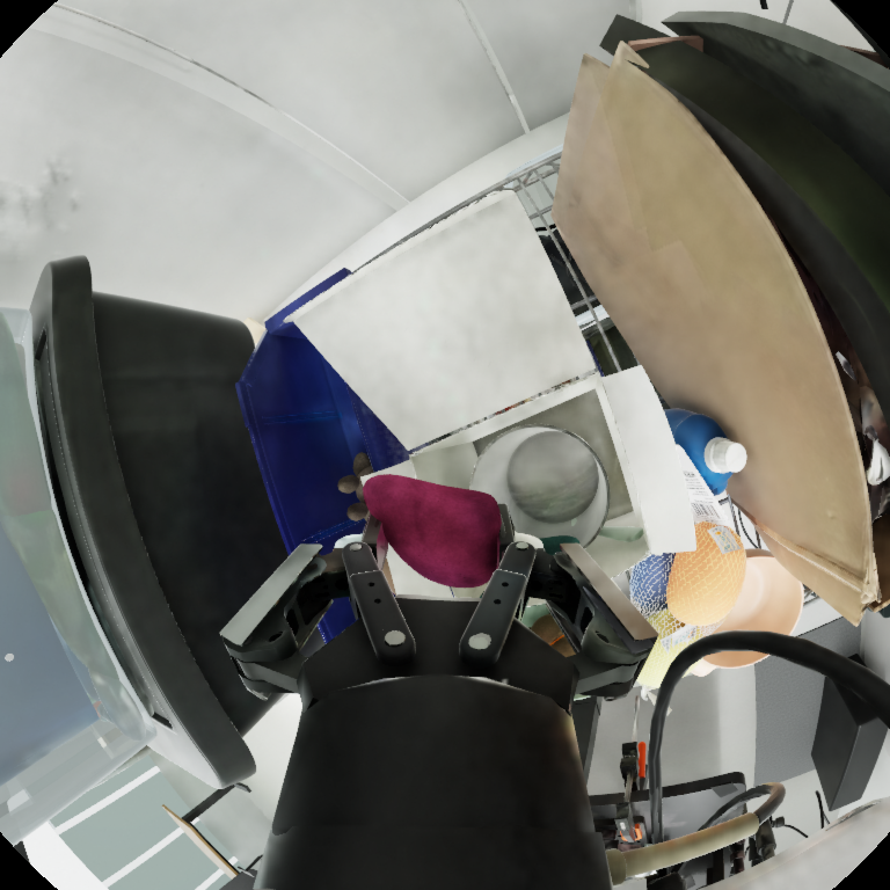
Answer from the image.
* **measured fingertip distance to the brown cardboard box located at 720,314:** 193 mm
* **fingertip-to-white box located at 457,319 displacement:** Right: 9 mm, then up: 97 mm, then forward: 39 mm
